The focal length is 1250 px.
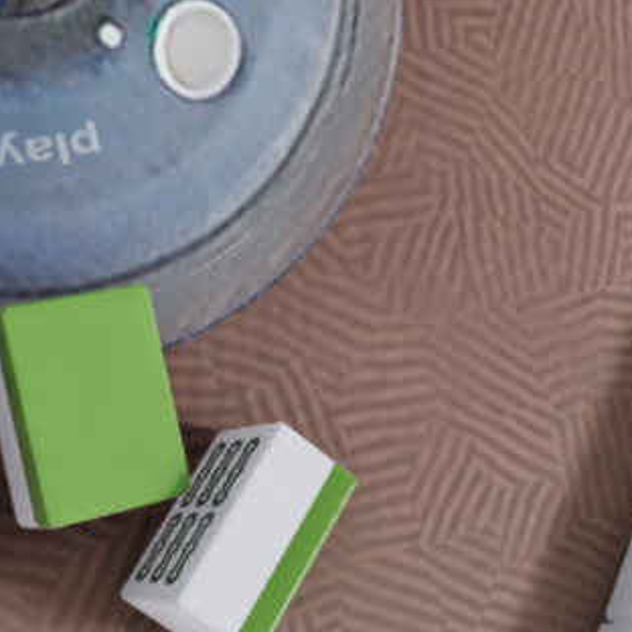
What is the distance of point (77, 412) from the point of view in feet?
0.900

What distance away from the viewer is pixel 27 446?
0.882 feet

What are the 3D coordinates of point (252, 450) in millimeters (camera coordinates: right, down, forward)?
(-15, 31, 289)

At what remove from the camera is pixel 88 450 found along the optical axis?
274mm

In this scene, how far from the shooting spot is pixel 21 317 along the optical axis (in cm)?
27.2

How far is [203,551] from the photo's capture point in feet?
0.896

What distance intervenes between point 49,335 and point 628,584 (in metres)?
0.190

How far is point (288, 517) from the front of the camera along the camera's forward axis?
284mm

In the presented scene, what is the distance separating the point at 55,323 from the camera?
0.275 meters

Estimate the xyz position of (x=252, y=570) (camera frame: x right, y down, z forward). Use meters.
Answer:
(-0.014, 0.057, 0.277)

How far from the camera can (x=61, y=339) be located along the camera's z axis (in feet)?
0.902

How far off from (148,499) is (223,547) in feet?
0.067

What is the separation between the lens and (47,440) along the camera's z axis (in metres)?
0.270

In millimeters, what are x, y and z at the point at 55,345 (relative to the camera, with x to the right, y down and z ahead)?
(-57, 7, 274)
